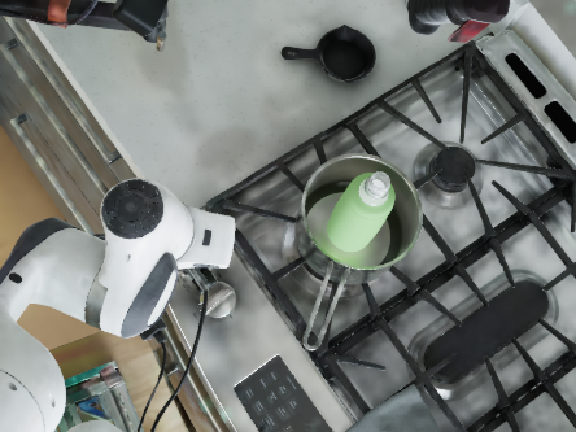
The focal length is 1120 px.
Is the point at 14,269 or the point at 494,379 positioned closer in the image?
the point at 14,269

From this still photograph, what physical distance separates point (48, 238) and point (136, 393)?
0.511m

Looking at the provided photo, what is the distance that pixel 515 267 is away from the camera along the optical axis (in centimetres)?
174.7

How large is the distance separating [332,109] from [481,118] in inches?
10.15

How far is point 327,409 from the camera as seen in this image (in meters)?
1.561

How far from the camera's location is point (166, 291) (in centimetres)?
128.4

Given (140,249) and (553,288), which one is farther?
(553,288)

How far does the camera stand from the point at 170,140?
1.693m

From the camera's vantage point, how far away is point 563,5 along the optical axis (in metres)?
0.930

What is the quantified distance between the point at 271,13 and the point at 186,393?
75.1 cm

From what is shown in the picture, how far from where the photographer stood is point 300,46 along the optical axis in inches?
70.31

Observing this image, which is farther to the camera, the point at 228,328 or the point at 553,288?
the point at 553,288

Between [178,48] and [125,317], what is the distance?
625mm

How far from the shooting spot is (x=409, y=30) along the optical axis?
72.04 inches

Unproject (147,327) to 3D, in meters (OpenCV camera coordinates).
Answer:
(-0.161, 0.128, 1.277)

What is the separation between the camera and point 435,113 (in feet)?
5.691

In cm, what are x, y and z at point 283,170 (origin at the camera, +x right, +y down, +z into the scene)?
(-0.7, -6.7, 166.0)

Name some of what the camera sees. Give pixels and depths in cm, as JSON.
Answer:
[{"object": "small black pan", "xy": [344, 56], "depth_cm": 179.0}, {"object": "steel pot", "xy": [337, 170], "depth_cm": 160.4}]
